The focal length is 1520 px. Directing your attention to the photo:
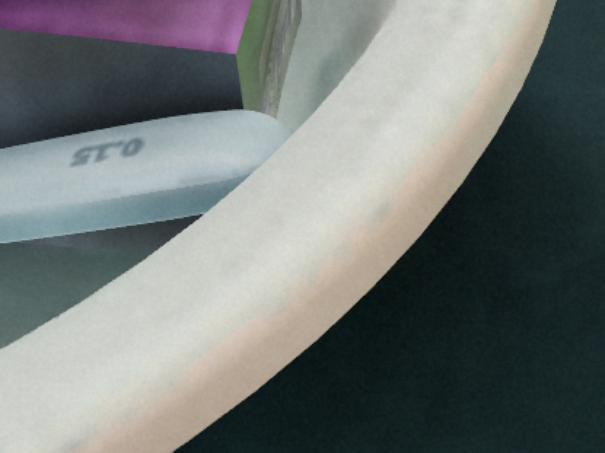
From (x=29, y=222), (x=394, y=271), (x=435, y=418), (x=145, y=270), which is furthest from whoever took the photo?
(x=394, y=271)

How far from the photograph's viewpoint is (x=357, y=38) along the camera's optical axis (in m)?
0.230

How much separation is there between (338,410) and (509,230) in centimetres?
4.6

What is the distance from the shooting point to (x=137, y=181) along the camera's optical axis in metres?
0.181

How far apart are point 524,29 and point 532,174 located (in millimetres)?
106

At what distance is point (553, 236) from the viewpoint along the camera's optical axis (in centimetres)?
25.6

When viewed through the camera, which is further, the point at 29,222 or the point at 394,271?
the point at 394,271

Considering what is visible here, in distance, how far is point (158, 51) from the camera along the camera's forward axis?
0.182 metres

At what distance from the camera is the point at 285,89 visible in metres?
0.260

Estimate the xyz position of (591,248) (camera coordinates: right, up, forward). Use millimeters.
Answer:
(47, -3, 253)

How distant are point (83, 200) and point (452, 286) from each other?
0.083 metres

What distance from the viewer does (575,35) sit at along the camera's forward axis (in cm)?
29.2

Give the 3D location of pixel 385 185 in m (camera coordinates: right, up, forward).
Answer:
(0.008, 0.004, 0.144)

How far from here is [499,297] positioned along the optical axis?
9.71 inches

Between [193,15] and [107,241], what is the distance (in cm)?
3.9

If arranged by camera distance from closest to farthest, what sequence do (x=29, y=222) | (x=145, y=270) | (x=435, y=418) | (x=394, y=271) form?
(x=145, y=270) < (x=29, y=222) < (x=435, y=418) < (x=394, y=271)

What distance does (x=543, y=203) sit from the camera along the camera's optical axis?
261 mm

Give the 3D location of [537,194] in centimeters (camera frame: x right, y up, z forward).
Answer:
(3.9, 0.6, 26.3)

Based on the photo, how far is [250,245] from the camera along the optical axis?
13.7 cm

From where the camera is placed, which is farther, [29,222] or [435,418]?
[435,418]

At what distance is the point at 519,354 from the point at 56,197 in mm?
86

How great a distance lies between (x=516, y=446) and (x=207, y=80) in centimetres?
7.7
